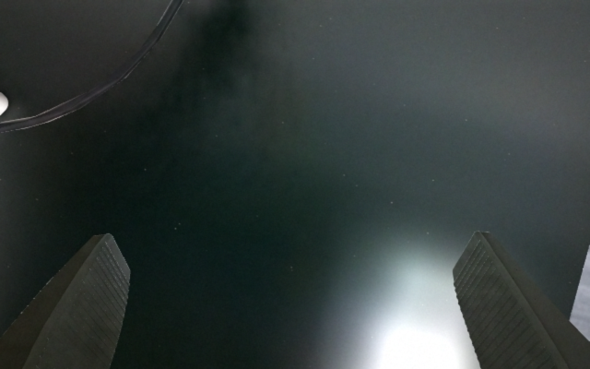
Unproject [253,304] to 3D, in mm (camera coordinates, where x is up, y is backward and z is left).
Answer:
(-95, -313, 32)

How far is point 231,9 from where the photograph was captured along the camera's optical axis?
324 mm

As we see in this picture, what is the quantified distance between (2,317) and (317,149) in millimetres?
284

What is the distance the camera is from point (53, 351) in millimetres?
85

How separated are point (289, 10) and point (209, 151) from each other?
13.2 cm

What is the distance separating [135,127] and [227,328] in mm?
176

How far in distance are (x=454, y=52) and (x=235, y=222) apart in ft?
0.73

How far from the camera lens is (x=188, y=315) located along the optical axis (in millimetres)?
314

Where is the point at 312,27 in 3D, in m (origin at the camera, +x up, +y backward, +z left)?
(0.128, -0.322, -0.015)

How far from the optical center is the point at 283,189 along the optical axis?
31.7 centimetres

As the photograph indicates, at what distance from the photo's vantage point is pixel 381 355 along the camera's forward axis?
1.019 feet

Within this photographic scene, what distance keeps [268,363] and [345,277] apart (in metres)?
0.09

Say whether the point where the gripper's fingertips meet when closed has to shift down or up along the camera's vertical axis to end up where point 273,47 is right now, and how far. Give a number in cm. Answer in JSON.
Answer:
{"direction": "up", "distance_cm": 13.1}

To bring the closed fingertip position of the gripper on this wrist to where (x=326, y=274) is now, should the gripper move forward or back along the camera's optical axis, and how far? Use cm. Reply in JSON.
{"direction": "forward", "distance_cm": 19.6}

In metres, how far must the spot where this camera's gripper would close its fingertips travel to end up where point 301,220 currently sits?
0.20

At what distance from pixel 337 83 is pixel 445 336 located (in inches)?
8.54

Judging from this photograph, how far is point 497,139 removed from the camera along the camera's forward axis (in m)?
0.32

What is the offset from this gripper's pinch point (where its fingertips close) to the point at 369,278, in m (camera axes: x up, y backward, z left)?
(-0.054, -0.195, -0.058)

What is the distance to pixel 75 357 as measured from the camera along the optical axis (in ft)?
0.31

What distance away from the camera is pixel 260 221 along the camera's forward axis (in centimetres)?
31.6

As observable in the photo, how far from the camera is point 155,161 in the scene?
12.56 inches

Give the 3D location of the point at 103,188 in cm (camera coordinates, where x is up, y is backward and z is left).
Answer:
(-0.3, -31.9, 15.4)
